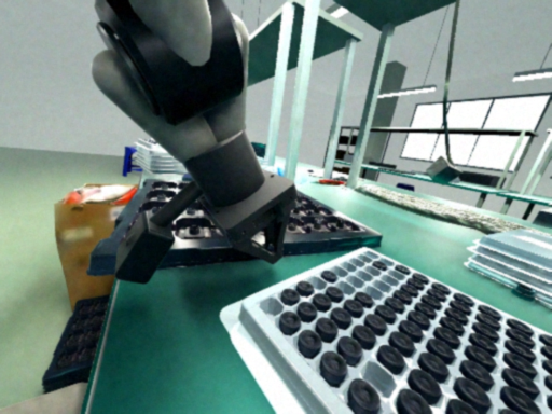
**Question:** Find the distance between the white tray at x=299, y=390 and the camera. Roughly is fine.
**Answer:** Maybe 11 centimeters.

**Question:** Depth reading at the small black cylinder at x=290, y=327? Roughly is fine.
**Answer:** Maybe 13 centimeters.

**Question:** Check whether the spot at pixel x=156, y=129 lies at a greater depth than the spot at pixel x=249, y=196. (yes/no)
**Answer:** no

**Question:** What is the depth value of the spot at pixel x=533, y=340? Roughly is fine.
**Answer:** That's 15 centimeters.

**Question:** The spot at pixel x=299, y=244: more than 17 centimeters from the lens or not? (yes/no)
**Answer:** yes

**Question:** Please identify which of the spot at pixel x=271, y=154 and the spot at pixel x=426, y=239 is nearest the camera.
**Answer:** The spot at pixel x=426, y=239 is in front.

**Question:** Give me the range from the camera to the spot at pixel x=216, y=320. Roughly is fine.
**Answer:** The depth is 17 centimeters.

